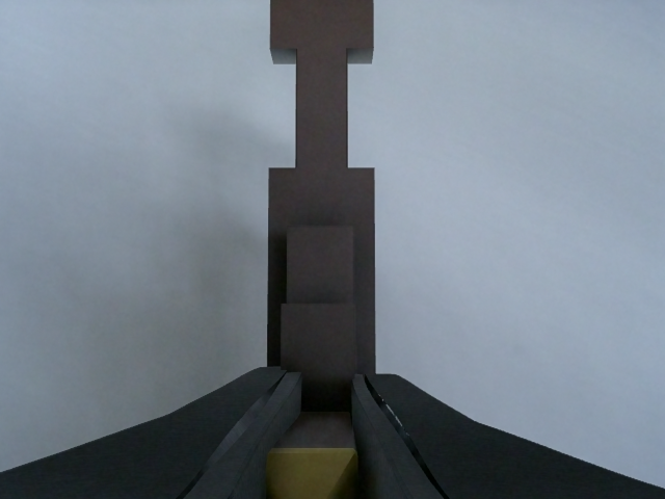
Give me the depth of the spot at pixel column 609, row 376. 19.7cm
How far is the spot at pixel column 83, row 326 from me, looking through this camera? 19.6cm
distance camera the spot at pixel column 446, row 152 20.0cm
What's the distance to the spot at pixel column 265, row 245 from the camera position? 19.8cm
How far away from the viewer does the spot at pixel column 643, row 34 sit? 20.2cm
